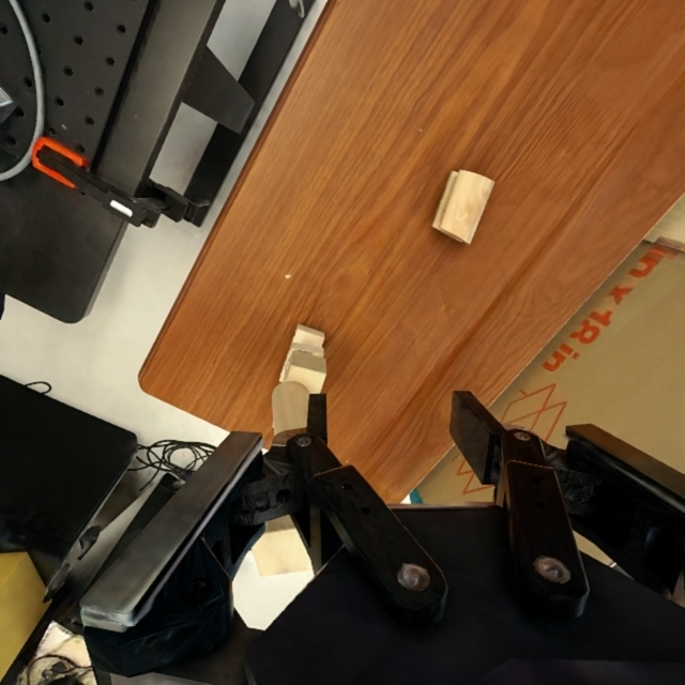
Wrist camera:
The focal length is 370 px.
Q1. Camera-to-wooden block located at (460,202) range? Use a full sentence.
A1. In camera coordinates, the wooden block located at (460,202) has a depth of 30.4 centimeters.

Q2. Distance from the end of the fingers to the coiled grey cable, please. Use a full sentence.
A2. The coiled grey cable lies roughly 38.1 centimeters from the fingertips.

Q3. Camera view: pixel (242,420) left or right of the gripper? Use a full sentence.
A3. The lateral correction needed for pixel (242,420) is to the left.

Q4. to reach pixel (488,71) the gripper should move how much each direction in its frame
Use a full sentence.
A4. Along the gripper's own axes, pixel (488,71) is offset from the fingertips by 10.5 centimeters to the right, 19.8 centimeters up and 18.5 centimeters forward.

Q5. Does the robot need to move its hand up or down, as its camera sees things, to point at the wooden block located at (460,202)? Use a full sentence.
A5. To be aimed dead at the wooden block located at (460,202), I should move in my camera view up.

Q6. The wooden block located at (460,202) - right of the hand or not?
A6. Yep.

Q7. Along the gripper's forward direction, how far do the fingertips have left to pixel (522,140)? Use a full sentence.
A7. In the pointing direction, the distance still to close between the jaws and pixel (522,140) is 19.1 centimeters.

